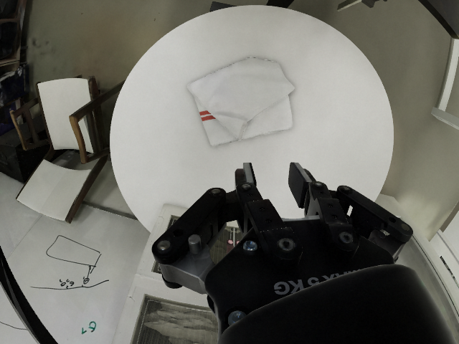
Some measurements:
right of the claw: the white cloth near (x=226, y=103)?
No.
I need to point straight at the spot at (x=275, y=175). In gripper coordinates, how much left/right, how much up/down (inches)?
4.0in right; 6.9in down.
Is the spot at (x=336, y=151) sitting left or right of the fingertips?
Right.
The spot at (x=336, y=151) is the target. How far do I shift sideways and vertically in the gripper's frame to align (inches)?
11.0in right; 3.8in down.
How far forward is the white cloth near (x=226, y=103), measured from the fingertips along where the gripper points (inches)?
13.1in.
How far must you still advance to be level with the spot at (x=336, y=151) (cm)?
33.9cm.
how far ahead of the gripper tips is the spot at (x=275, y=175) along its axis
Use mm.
352mm.
